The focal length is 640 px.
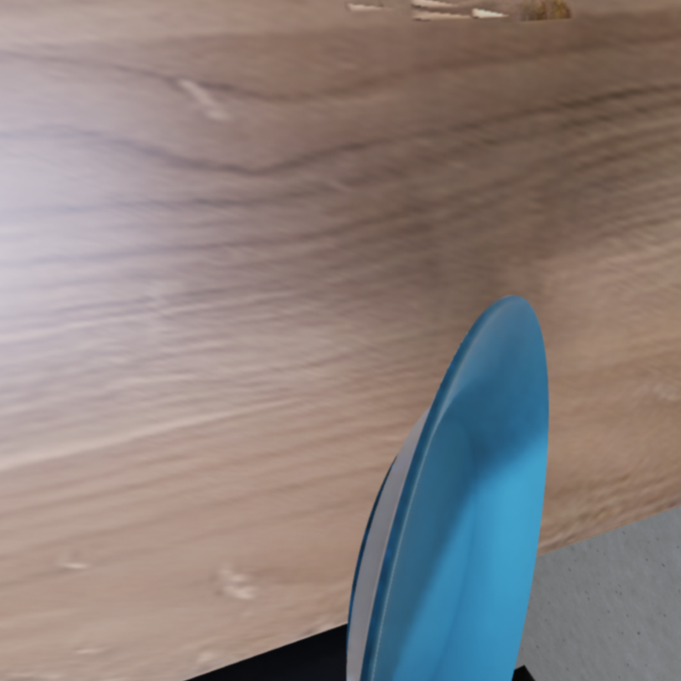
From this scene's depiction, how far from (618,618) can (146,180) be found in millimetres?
977

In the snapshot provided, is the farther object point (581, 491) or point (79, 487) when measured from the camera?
point (581, 491)

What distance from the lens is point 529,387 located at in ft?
0.425

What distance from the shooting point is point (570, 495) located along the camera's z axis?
27.0 cm

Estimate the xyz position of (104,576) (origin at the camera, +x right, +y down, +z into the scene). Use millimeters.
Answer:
(-76, 76, 210)

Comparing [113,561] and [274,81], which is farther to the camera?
[113,561]

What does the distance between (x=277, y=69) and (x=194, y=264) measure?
0.190 ft

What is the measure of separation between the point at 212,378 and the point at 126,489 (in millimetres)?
44

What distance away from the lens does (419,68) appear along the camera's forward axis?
0.612 feet

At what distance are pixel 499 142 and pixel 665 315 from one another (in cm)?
10.7

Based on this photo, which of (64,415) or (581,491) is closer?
(64,415)

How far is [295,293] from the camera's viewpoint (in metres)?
0.198

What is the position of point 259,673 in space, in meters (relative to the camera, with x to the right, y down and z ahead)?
(-0.035, 0.143, 0.277)

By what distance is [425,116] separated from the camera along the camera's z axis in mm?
192

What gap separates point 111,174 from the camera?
170mm

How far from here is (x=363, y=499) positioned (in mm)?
234

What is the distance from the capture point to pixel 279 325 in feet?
0.657

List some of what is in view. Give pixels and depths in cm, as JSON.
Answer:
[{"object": "blue round disc", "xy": [461, 580], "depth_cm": 13.1}]
